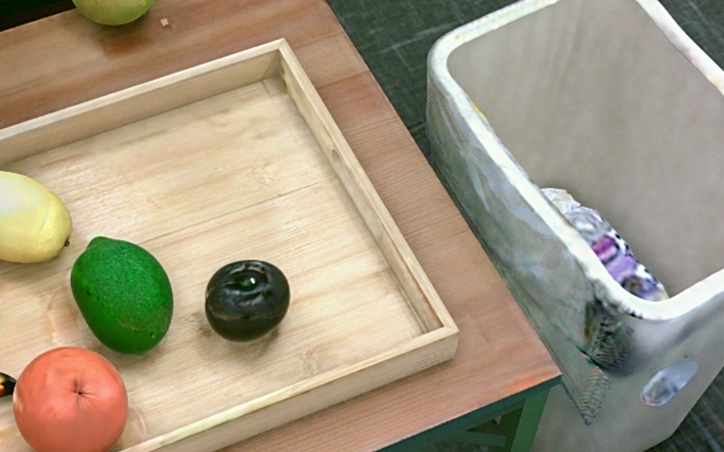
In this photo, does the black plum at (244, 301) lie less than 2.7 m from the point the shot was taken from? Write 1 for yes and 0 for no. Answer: 1
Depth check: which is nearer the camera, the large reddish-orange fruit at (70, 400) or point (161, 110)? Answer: the large reddish-orange fruit at (70, 400)
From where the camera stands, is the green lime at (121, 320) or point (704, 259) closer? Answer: the green lime at (121, 320)
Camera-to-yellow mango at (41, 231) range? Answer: about 1.37 m
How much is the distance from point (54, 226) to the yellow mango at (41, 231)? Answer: about 0.01 m
